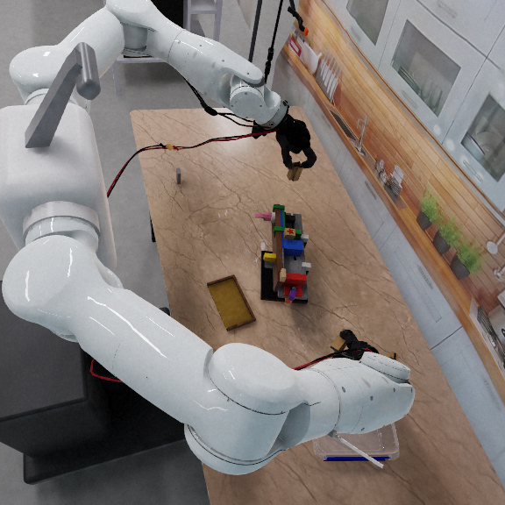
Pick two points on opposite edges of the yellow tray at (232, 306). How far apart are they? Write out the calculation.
True span ≈ 15.2 cm
Opposite edges: (220, 278), (241, 326)
Span in pixels = sqrt((241 - 220)^2 + (326 - 278)^2) = 52 px
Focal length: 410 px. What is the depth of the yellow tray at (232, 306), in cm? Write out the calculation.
Depth = focal length * true span / span in pixels = 410 * 15.2 / 52 = 119.8 cm
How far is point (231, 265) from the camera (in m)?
1.21
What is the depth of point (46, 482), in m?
1.46
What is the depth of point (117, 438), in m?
1.44
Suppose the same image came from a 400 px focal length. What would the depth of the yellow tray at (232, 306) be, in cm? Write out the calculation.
Depth = focal length * true span / span in pixels = 400 * 15.2 / 52 = 116.9 cm
